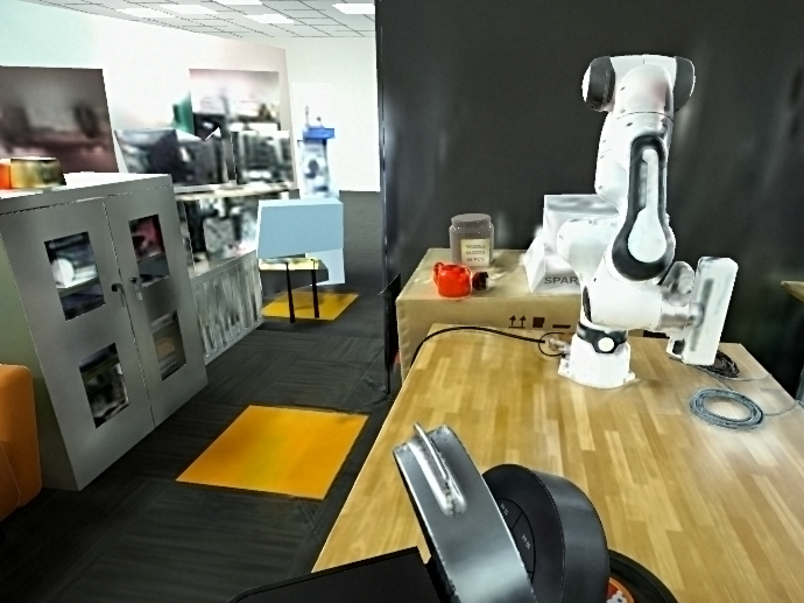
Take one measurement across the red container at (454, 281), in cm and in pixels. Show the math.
Physical size ~ 18.2 cm
Endpoints: (433, 279), (487, 286)
Apparent size = sqrt((487 - 433)**2 + (286 - 279)**2) = 54 px
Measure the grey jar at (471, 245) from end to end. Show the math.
Physical size ~ 19.9 cm
Endpoints: (471, 213), (471, 265)
Apparent size = 265 - 213 = 52 px
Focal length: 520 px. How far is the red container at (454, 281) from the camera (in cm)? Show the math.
Distance = focal length * physical size / apparent size = 520 * 18.2 / 54 = 175.3 cm
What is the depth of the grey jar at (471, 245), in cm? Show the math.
Distance = focal length * physical size / apparent size = 520 * 19.9 / 52 = 199.0 cm
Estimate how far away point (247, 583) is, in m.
1.593
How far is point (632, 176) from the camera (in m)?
0.894
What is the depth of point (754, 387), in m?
1.251
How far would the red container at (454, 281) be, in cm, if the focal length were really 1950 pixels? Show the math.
Distance = focal length * physical size / apparent size = 1950 * 18.2 / 54 = 657.2 cm
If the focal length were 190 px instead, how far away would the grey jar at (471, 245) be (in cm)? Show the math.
Distance = focal length * physical size / apparent size = 190 * 19.9 / 52 = 72.7 cm
